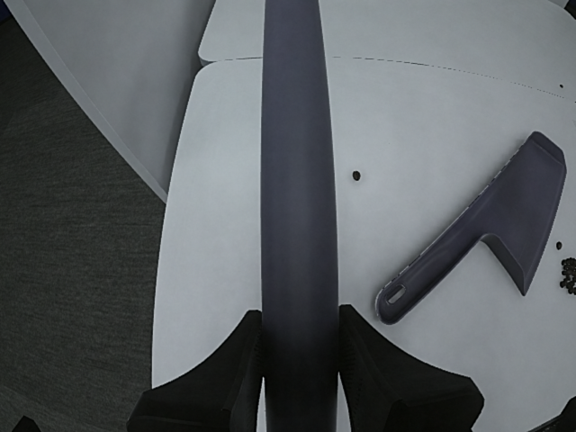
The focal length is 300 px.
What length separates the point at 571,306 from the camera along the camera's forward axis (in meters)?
0.23

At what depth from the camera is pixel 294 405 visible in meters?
0.09

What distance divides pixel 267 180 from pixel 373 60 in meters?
0.35

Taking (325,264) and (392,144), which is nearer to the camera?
(325,264)

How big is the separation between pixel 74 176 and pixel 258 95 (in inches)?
52.24

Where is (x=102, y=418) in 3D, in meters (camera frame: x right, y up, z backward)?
(-0.719, -0.781, -0.793)

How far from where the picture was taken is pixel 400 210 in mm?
278

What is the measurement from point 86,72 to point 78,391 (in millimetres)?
1249

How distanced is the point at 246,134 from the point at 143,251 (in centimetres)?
91.6

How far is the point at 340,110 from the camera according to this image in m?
0.33

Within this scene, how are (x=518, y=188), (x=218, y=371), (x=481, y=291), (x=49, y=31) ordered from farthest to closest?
(x=518, y=188) → (x=481, y=291) → (x=49, y=31) → (x=218, y=371)

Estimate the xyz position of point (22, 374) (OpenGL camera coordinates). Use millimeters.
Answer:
(-1231, -735, -826)

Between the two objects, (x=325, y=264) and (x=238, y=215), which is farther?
(x=238, y=215)

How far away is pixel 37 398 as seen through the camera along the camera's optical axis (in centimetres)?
79.3

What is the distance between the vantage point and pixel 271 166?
0.10m

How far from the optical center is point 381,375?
6.2cm

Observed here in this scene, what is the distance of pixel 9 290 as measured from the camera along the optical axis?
97.4 centimetres

